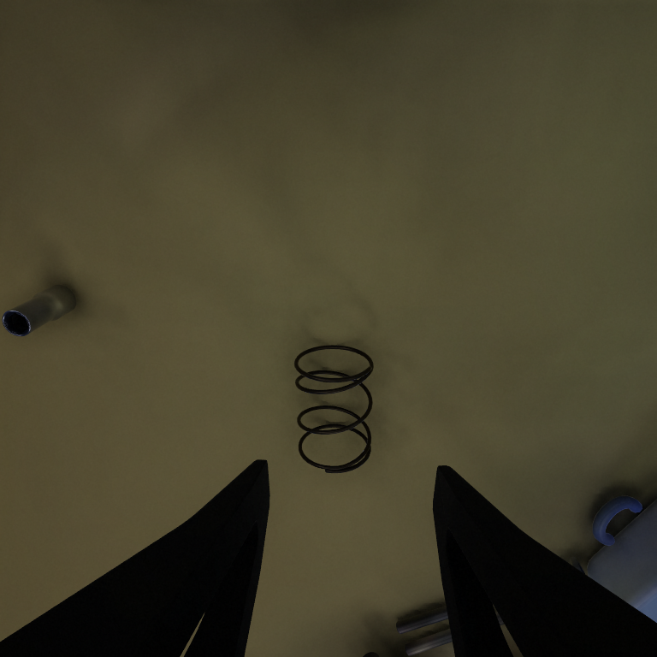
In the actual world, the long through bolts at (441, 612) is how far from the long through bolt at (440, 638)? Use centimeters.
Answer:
2 cm.
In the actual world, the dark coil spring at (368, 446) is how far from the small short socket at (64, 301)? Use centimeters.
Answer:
12 cm.
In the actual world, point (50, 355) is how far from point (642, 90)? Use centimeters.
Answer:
23 cm.
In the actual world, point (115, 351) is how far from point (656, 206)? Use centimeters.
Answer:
20 cm.
